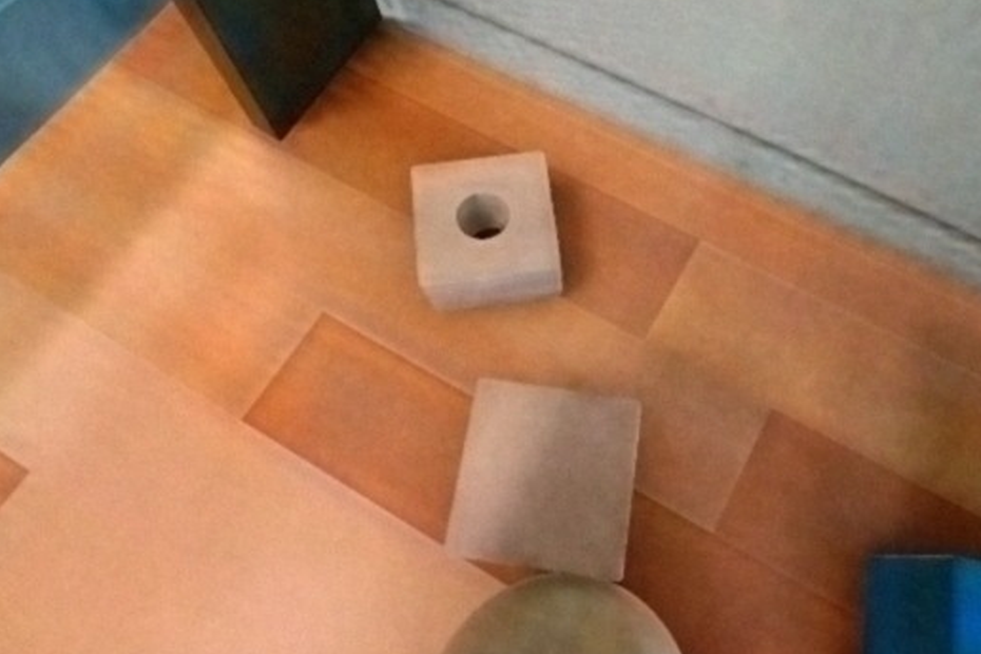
Operator: Ignore everything else; how wide is the square block at (529, 272)?
Options: 5.9 cm | 3.0 cm | 23.0 cm | 11.6 cm
Robot: 3.0 cm
Operator: Looking at this photo, what's the depth of the wooden cube at (527, 470)?
Options: 9.7 cm | 14.1 cm | 20.6 cm
Robot: 9.7 cm
Operator: For my lab report, what is the width of the wooden cube at (527, 470)?
Options: 1.7 cm | 1.0 cm | 2.8 cm | 4.6 cm
Robot: 2.8 cm
Operator: From the camera, how far is the square block at (529, 272)?
Options: 12.5 cm | 24.8 cm | 6.3 cm
Robot: 12.5 cm
